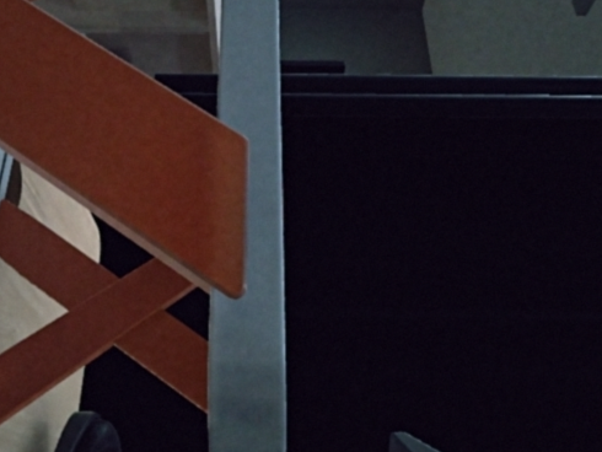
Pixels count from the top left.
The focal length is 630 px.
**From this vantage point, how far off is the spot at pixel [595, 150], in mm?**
1781mm

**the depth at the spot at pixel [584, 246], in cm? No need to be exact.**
181cm

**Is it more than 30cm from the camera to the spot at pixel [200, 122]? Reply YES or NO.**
NO

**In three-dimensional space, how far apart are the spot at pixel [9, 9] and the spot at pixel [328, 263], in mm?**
1590mm

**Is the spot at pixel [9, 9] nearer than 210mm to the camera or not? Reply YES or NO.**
YES

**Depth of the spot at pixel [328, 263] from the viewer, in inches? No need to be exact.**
67in

